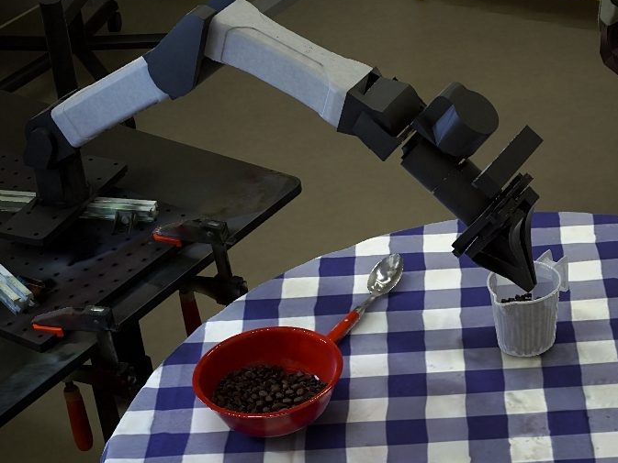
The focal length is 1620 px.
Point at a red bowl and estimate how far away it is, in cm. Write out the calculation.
Pixel: (305, 350)
Edges: (192, 381), (337, 381)
Size in the image = 337 - 192 = 145 px
Real size ~ 15.9 cm
Depth = focal length * real size / size in the image = 1620 * 15.9 / 145 = 177.6 cm
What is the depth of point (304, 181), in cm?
367.6
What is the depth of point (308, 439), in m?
1.745
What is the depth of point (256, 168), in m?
2.208
